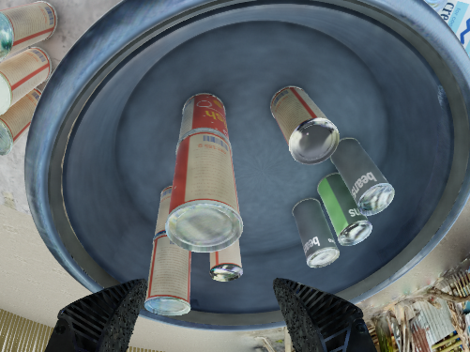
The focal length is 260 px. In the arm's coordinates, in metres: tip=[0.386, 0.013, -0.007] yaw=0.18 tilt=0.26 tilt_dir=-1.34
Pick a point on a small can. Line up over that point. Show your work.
Small can: at (201, 154)
Spot straight below the gripper: (209, 224)
Offset right in the image ≈ -0.005 m
Offset up in the image ≈ 0.021 m
Image right, in the arm's axes = (cos(yaw), sin(yaw)) = (cos(0.18), sin(0.18)) = (0.984, 0.179)
Image up, in the arm's axes = (-sin(yaw), cos(yaw)) = (-0.179, 0.984)
Move = offset right · image right + offset up · image up = -0.005 · (0.984, 0.179) + 0.021 · (-0.179, 0.984) = (-0.009, 0.020) m
Target = tip + move = (0.386, 0.013) + (-0.009, 0.020) = (0.377, 0.033) m
Length of the move = √((-0.009)² + 0.020²) = 0.022 m
Lined up to begin with (within 0.02 m)? 0.022 ≥ 0.02, so no
